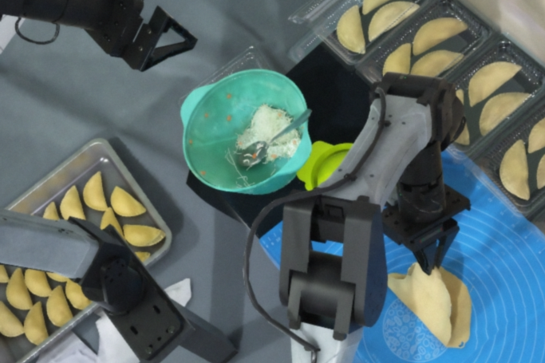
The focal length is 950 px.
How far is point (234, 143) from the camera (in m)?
1.441
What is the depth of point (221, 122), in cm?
141.6
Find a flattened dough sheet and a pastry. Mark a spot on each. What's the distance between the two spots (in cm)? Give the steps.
Flattened dough sheet: pixel (449, 313), depth ~ 121.1 cm
Pastry: pixel (91, 188), depth ~ 175.5 cm
Offset in the image plane ~ 60.6 cm
Depth offset = 175.5 - 121.1 = 54.4 cm
Distance = sqrt(offset in the image plane**2 + depth offset**2) = sqrt(60.6**2 + 54.4**2) = 81.4 cm
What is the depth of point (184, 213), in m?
1.697
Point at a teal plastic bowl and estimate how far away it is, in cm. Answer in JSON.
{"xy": [240, 97], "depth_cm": 140.7}
